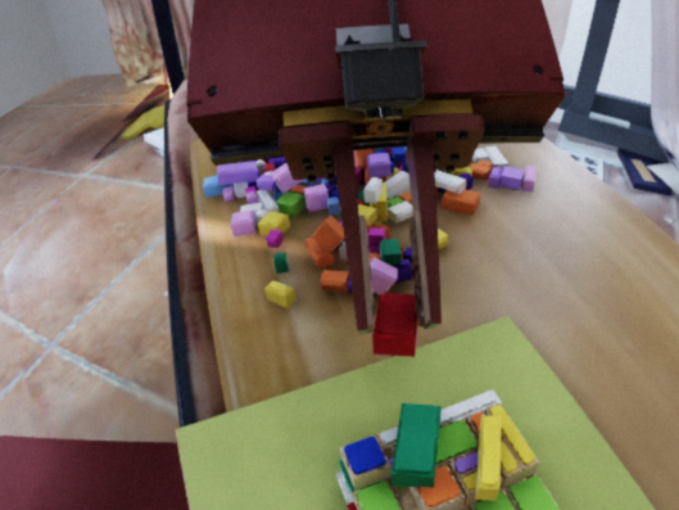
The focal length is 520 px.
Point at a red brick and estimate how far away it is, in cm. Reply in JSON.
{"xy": [388, 329], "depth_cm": 18.8}
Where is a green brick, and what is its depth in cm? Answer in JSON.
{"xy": [424, 438], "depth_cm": 18.8}
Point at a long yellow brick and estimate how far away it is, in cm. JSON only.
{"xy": [488, 469], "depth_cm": 17.6}
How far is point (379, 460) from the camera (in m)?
0.20
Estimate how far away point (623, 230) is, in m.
0.34
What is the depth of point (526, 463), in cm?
18.8
